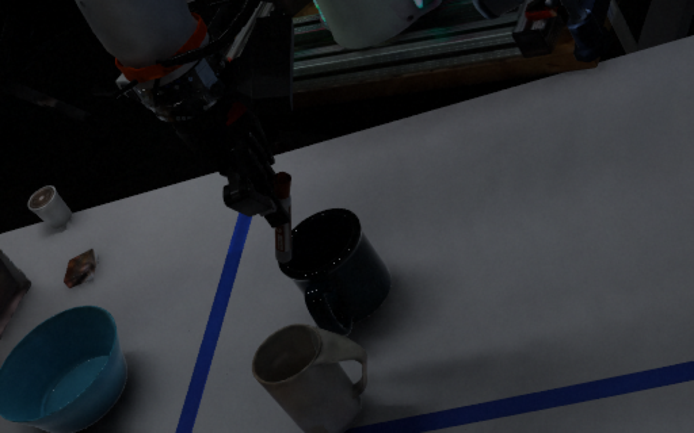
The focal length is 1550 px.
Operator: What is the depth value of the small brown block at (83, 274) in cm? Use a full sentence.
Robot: The camera's distance to the small brown block at (83, 274) comes out to 207cm.
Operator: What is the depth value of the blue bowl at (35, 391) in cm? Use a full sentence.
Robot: The camera's distance to the blue bowl at (35, 391) comes out to 192cm.
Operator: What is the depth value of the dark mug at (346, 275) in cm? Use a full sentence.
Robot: The camera's distance to the dark mug at (346, 275) comes out to 171cm.
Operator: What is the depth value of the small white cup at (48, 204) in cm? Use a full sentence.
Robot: The camera's distance to the small white cup at (48, 204) comes out to 218cm.
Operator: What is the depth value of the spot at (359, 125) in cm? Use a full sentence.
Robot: The camera's distance to the spot at (359, 125) comes out to 214cm.
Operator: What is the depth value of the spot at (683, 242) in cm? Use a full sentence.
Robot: The camera's distance to the spot at (683, 242) comes out to 160cm.
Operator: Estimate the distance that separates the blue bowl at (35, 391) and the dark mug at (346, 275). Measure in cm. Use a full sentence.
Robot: The Euclidean distance from the blue bowl at (35, 391) to the dark mug at (346, 275) measures 46cm.
